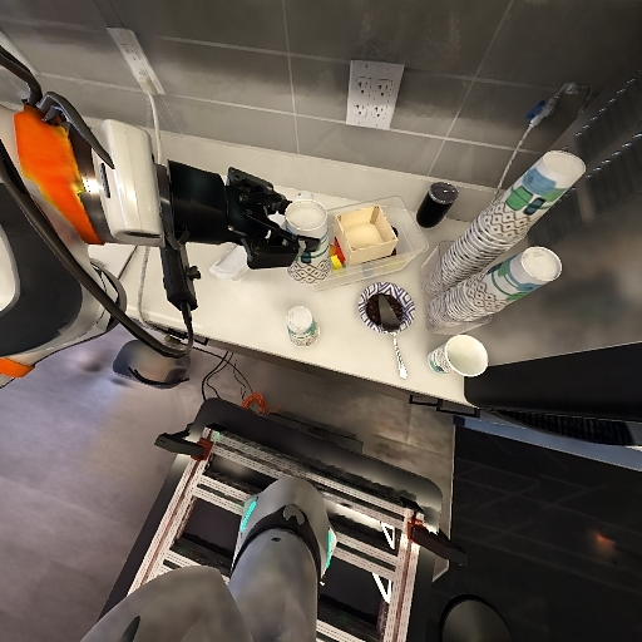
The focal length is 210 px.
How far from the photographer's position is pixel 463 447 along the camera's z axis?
122.9 centimetres

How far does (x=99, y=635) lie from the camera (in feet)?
0.356

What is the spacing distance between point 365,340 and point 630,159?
0.506 m

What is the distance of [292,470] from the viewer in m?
0.441

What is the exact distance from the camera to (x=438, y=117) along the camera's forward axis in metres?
0.494

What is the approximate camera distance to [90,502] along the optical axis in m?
1.157

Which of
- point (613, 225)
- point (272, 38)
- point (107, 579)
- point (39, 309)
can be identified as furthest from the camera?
point (107, 579)

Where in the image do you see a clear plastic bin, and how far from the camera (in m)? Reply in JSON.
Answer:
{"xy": [409, 230], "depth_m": 0.576}

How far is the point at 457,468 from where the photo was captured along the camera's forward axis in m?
1.195

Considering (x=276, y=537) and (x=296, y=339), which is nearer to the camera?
(x=276, y=537)

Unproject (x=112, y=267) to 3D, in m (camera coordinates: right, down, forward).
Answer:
(-0.649, -0.166, 0.643)

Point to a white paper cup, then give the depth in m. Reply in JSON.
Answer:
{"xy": [460, 363], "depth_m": 0.502}

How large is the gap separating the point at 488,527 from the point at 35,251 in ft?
6.065

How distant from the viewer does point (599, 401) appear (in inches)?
10.43

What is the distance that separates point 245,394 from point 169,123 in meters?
1.298

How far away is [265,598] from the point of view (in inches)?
7.93

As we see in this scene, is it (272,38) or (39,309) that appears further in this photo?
(272,38)

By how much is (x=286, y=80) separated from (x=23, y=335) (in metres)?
0.708

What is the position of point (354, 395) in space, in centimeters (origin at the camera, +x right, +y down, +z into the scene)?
(21.3, 47.9, 132.9)

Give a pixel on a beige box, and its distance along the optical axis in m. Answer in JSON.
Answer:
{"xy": [355, 242], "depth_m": 0.610}
